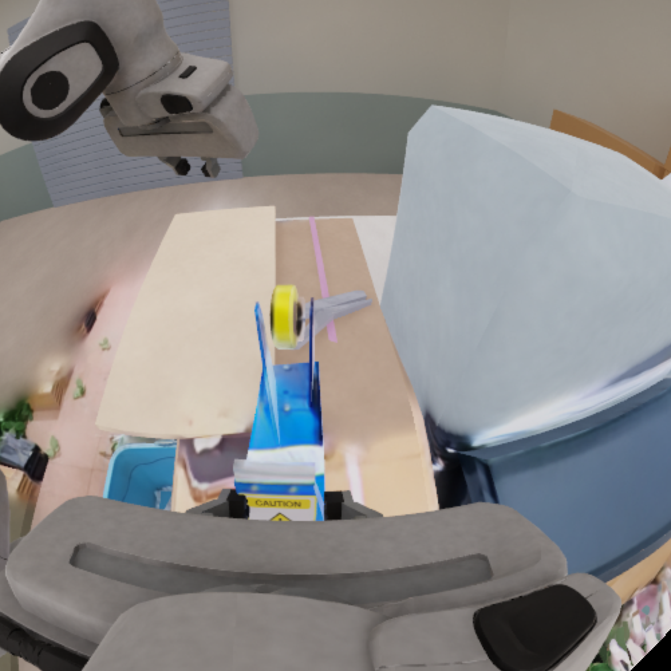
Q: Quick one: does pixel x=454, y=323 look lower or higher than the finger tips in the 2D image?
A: higher
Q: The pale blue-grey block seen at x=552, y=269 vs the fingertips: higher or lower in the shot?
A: higher
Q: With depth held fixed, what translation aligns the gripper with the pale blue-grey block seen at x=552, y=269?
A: right: 197 mm, up: 140 mm
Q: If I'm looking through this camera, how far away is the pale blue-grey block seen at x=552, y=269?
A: 204 mm
